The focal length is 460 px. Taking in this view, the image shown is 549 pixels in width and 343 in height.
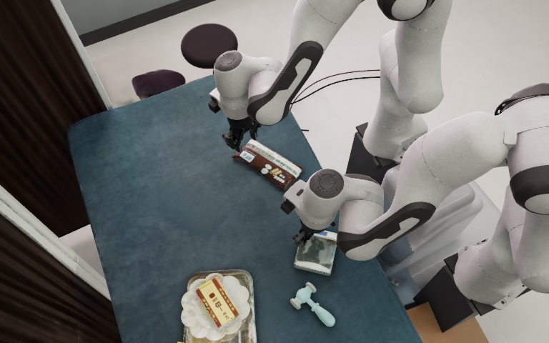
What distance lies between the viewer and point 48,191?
1799 millimetres

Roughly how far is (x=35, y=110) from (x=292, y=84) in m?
0.91

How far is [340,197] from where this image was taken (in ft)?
3.13

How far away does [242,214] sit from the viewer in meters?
1.37

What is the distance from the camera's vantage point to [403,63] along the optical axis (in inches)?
43.53

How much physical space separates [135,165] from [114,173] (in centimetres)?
6.8

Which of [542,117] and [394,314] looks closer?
[542,117]

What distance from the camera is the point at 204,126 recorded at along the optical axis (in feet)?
5.04

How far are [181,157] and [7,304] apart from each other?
63.5 centimetres

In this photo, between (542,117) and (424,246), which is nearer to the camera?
(542,117)

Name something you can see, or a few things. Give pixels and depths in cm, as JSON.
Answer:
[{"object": "light blue toy hammer", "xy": [304, 297], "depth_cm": 121.2}, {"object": "brown snack package", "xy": [276, 171], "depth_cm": 141.9}]

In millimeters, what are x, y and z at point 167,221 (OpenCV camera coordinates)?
(-317, 150, 1364)

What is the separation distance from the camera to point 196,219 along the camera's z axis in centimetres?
136.7

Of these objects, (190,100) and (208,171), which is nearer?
(208,171)

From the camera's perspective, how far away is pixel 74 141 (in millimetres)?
1512

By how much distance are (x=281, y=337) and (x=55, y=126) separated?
1.02 meters

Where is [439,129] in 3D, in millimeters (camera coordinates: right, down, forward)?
(277, -70, 768)

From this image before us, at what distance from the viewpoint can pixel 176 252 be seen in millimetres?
1316
